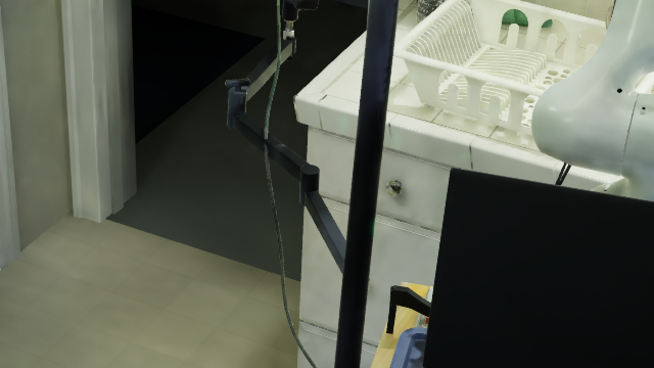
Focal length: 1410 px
How much distance lies between the spot at pixel (x=409, y=314) and the white dish rack located at (x=495, y=82), point to point? (in cm) A rough figure will do. Just the number.
54
Which is farther from the spot the photo was taken from, the spot at pixel (x=574, y=110) or the white dish rack located at (x=495, y=82)?
white dish rack located at (x=495, y=82)
Tell me the distance from the camera to the spot at pixel (x=181, y=169). (in cm) A rough figure will do. Just the number.
413
depth of the spot at pixel (x=207, y=238)
(in cm) A rough figure will do. Just the number.
383
Tell me the distance from the viewpoint to the spot at pixel (x=616, y=193). (in cm) A rough figure will do. Just the number.
186
Based on this photo, what's the distance between the spot at pixel (x=405, y=175) and the spot at pixel (x=616, y=193)? (in cm) A rough figure will do. Just the number.
77
Of the two, the spot at pixel (x=405, y=175) and the spot at pixel (x=409, y=314), which is closest to the camera?
spot at pixel (x=409, y=314)
